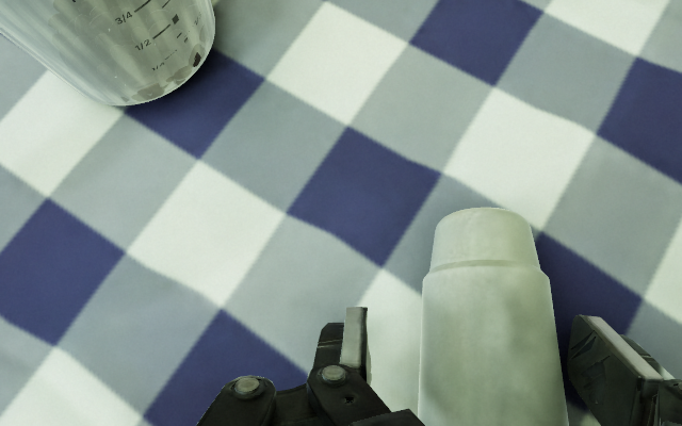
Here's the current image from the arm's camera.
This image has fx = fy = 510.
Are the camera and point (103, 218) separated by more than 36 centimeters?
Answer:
no
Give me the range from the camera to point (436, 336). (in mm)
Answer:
about 145 millimeters
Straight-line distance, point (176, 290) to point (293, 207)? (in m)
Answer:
about 0.052 meters
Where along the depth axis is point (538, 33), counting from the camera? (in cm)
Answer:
about 20.9 centimeters
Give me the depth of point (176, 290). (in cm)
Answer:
about 18.4 centimeters
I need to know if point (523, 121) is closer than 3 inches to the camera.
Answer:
no
